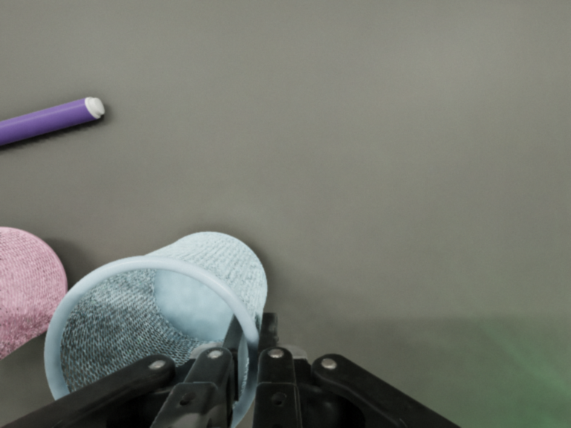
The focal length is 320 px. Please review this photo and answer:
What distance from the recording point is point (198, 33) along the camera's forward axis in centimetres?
23.1

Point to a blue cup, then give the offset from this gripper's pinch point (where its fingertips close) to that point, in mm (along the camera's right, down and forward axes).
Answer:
[200,305], offset (-48, 6, 71)

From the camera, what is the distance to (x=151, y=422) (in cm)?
10.3

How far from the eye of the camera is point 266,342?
0.126 metres

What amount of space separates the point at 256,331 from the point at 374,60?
20.4 cm

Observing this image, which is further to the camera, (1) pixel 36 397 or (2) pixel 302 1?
(1) pixel 36 397

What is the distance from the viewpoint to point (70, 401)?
0.088 meters

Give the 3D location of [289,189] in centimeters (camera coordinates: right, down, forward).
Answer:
(0.3, -1.8, 23.9)

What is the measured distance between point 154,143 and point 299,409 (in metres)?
0.213

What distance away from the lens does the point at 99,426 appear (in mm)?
89

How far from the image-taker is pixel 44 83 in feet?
0.770

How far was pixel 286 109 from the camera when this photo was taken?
23.5 cm

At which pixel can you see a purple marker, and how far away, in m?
(79,114), 0.224 m

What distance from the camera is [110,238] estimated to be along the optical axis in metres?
0.243

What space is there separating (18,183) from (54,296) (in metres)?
0.093

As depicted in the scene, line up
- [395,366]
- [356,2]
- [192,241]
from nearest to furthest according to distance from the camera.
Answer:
[192,241], [356,2], [395,366]

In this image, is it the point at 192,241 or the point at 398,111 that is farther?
the point at 398,111

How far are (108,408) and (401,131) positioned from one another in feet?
0.755

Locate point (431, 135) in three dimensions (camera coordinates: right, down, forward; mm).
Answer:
(108, -58, 235)
